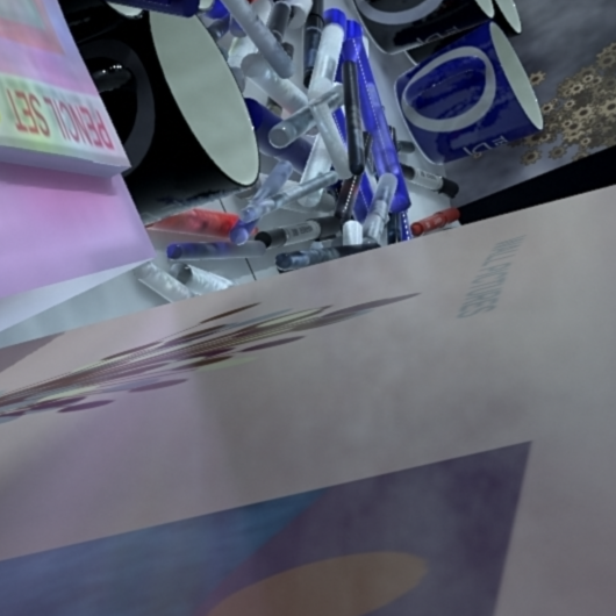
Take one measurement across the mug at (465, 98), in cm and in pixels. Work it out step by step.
Actual size ~ 8.5 cm
Opposite edges: (443, 48), (489, 149)
Size in pixels = sqrt((489 - 443)**2 + (149 - 48)**2) = 111 px
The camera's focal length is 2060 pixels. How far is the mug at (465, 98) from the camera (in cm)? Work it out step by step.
Distance from the camera = focal length * actual size / size in pixels = 2060 * 8.5 / 111 = 157.7 cm
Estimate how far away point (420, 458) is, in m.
0.371
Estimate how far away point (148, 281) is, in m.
0.955
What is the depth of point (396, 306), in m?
0.527
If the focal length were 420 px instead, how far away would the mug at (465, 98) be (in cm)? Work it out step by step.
Distance from the camera = focal length * actual size / size in pixels = 420 * 8.5 / 111 = 32.2 cm
